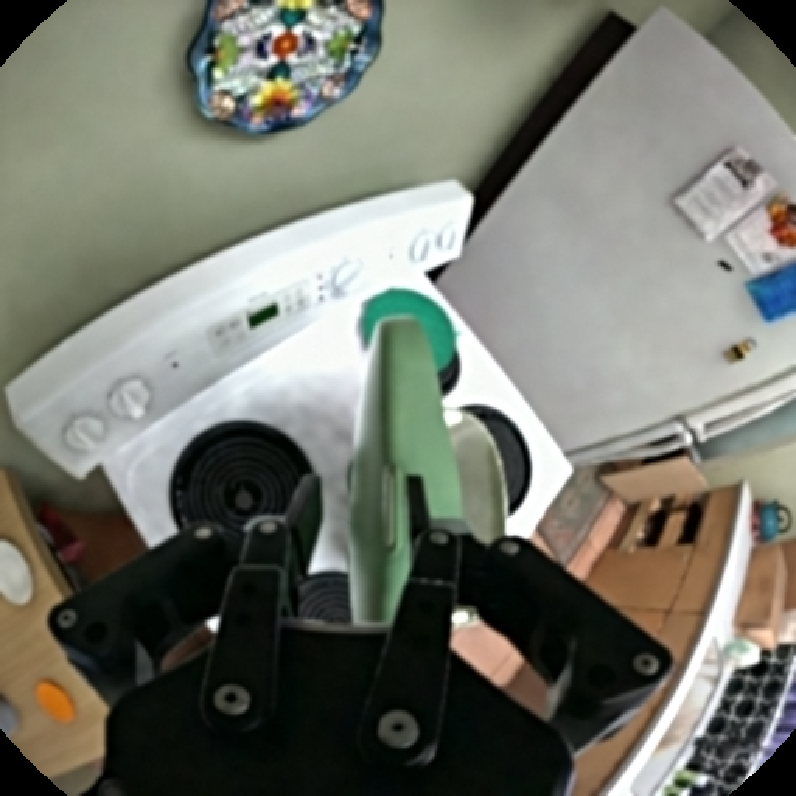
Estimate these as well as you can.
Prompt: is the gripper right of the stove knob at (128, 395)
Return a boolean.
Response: True

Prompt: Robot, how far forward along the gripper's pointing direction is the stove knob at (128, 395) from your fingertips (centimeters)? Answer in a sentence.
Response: The fingertips would draw even with the stove knob at (128, 395) after a forward move of 18.2 centimeters.

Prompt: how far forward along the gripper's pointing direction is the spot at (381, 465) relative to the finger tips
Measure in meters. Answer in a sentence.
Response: The gripper's remaining advance to be level with the spot at (381, 465) is 0.035 meters.

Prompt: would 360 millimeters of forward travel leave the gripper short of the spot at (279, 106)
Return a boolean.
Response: False

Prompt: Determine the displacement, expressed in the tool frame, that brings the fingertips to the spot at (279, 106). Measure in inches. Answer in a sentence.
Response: Using the gripper's own axes, the move from the fingertips to the spot at (279, 106) is 4.5 inches to the left, 12.1 inches up and 8.9 inches forward.

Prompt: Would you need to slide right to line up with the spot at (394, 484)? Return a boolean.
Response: True

